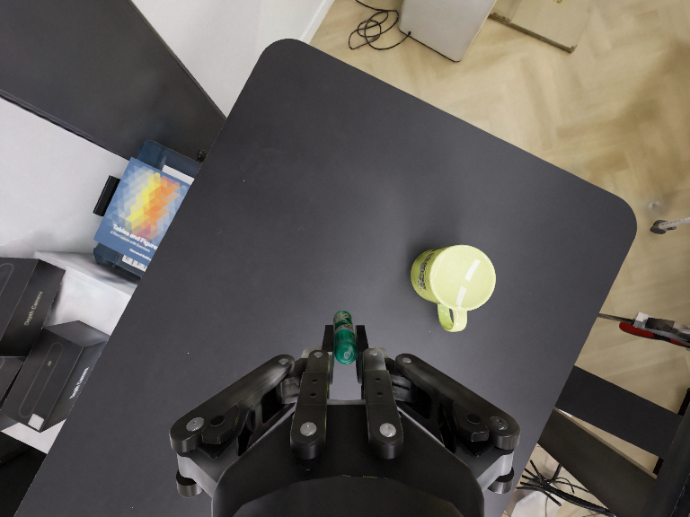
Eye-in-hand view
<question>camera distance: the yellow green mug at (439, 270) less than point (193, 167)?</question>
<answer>yes</answer>
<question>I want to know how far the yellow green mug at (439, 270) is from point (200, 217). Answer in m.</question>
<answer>0.384</answer>
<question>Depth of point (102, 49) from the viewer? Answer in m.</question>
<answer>0.559</answer>
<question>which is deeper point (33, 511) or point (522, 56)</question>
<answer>point (522, 56)</answer>
